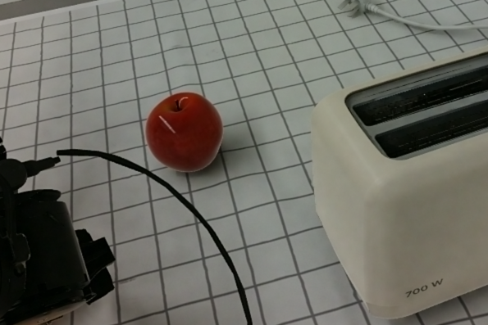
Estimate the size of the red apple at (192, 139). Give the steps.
Actual size ≈ 8.1 cm
Edges: (157, 104), (213, 160)
Size in pixels = √((213 - 157)² + (160 - 104)²) = 79 px
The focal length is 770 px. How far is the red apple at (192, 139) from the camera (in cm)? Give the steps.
Depth = focal length × actual size / size in pixels = 770 × 8.1 / 79 = 78.9 cm
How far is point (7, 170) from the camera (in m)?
0.538
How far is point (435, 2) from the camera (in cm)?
105.2
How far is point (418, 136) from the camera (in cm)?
59.5
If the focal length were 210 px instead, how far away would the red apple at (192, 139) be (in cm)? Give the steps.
Depth = focal length × actual size / size in pixels = 210 × 8.1 / 79 = 21.5 cm
